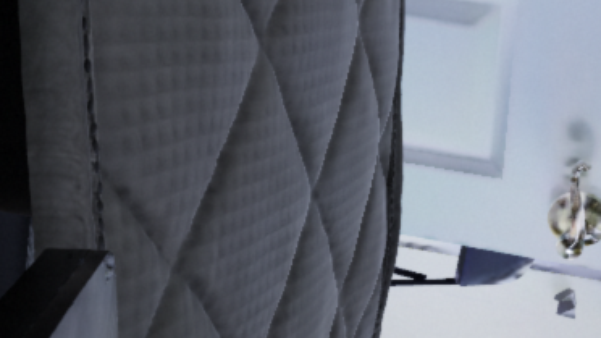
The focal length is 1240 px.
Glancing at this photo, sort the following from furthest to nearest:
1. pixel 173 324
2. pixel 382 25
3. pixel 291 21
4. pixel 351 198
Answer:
1. pixel 382 25
2. pixel 351 198
3. pixel 291 21
4. pixel 173 324

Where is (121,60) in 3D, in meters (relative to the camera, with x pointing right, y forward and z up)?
(-0.028, 0.197, 0.017)

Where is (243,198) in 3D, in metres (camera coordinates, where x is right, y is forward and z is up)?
(-0.011, 0.242, -0.006)

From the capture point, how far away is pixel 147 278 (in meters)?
0.209

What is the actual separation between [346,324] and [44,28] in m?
0.186

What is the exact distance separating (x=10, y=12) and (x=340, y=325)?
132mm

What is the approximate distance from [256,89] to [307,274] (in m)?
0.060

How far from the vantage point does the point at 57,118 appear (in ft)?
0.610

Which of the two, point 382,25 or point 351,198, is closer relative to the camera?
point 351,198

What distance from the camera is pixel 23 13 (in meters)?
0.185

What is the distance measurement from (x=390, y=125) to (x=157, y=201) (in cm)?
17.3

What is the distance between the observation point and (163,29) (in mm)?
207

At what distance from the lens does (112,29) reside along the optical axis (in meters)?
0.195

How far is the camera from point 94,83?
0.633 feet

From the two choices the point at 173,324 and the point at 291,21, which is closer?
the point at 173,324

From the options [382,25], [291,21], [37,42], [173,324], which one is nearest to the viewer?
[37,42]

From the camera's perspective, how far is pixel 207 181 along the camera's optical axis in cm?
22.9

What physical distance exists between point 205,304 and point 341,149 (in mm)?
81

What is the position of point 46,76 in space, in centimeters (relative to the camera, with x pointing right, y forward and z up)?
(-3.8, 18.5, 1.4)

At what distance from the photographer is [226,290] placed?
0.241m

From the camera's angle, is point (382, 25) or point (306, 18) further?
point (382, 25)

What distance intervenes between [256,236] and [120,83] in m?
0.062

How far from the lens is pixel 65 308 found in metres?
0.115
